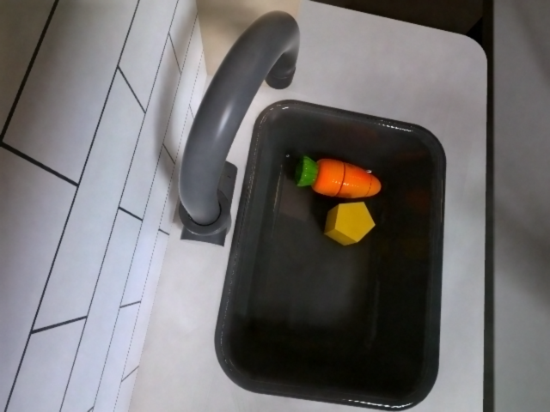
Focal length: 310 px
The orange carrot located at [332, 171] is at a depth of 30.1 centimetres.
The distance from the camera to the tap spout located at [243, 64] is 13.0 centimetres.
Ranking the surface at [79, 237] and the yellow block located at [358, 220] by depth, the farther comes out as the yellow block located at [358, 220].
